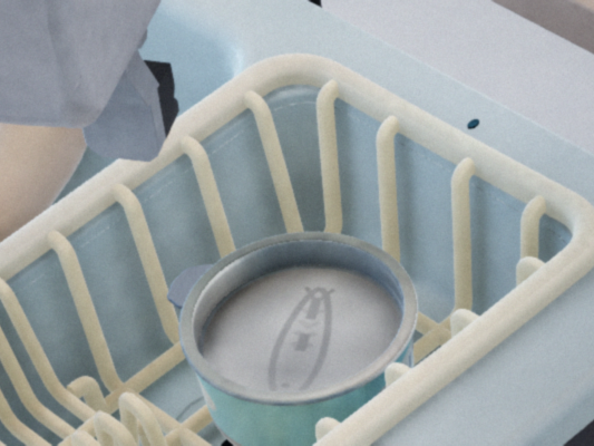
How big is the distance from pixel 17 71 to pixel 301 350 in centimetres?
22.4

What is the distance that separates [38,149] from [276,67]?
88 mm

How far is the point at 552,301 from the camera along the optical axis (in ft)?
2.113

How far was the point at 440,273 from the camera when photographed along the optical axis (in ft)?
2.363

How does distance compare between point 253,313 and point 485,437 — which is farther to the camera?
point 253,313

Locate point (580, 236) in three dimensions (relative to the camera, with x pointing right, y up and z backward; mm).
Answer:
(76, -4, -651)

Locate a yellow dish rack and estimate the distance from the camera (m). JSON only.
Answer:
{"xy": [464, 348], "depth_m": 0.627}

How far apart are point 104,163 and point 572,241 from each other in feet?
0.658

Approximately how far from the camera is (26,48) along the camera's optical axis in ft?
1.518

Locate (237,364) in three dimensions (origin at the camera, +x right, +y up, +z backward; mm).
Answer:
(-16, -39, -674)

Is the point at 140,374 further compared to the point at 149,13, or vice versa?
the point at 140,374

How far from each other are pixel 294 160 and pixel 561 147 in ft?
0.291

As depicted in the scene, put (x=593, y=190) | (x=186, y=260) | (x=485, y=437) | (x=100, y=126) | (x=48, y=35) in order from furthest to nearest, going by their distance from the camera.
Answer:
(x=186, y=260) > (x=593, y=190) > (x=485, y=437) > (x=100, y=126) > (x=48, y=35)

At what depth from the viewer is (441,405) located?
0.621 metres

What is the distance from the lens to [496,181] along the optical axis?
677 millimetres

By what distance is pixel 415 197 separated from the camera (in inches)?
28.03

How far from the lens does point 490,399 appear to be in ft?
2.037

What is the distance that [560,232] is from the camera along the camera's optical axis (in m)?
0.667
